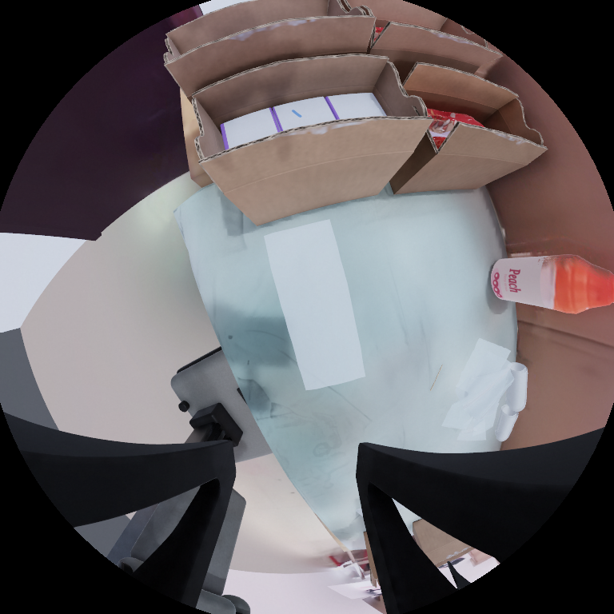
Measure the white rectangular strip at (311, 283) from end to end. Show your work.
Real span ≈ 26.0 cm
Opposite edges: (296, 227), (338, 384)
Apparent span = √((338 - 296)² + (384 - 227)²) = 163 px
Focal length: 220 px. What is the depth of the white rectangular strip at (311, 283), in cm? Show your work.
Distance = focal length × real span / apparent span = 220 × 26.0 / 163 = 35.1 cm
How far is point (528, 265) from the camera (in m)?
0.23
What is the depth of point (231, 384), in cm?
70.1
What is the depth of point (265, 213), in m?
0.27
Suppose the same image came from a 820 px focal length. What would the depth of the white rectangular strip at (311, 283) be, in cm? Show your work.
Distance = focal length × real span / apparent span = 820 × 26.0 / 163 = 130.8 cm
